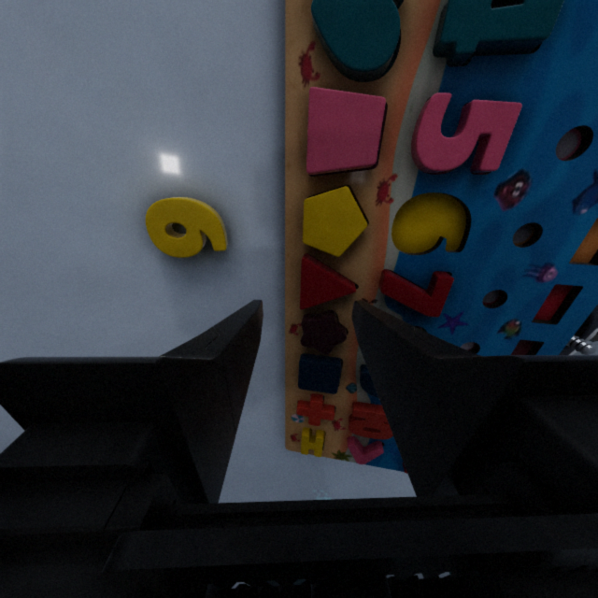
| spatial distance the yellow number located at (x=163, y=212) to the red cross block located at (x=316, y=402) | 16.9 centimetres. |
| depth order the red cross block located at (x=316, y=402) vs the red triangle block located at (x=317, y=290) - farther | The red cross block. |
| distance from camera to the yellow number located at (x=163, y=212) | 10.6 centimetres. |
| measured distance the pink trapezoid block located at (x=341, y=128) to the red triangle block located at (x=317, y=290) | 8.0 centimetres. |
| depth of the yellow pentagon block located at (x=324, y=212) | 11.1 centimetres. |
| the pink number located at (x=431, y=147) / the yellow pentagon block located at (x=324, y=212) distance | 5.2 centimetres. |
